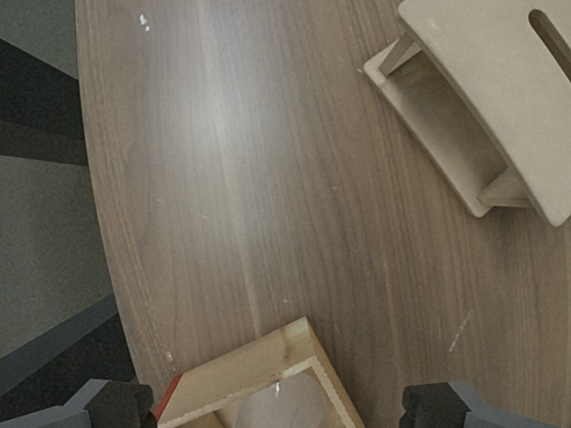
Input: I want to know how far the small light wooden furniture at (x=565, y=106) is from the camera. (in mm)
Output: 192 mm
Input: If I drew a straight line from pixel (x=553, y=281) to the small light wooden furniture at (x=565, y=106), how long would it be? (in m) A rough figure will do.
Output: 0.18 m
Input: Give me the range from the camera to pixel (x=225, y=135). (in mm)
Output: 303 mm
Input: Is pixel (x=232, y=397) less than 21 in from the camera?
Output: Yep
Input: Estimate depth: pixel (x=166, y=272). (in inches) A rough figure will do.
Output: 12 in
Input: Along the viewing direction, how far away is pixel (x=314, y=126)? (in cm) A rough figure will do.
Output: 30 cm
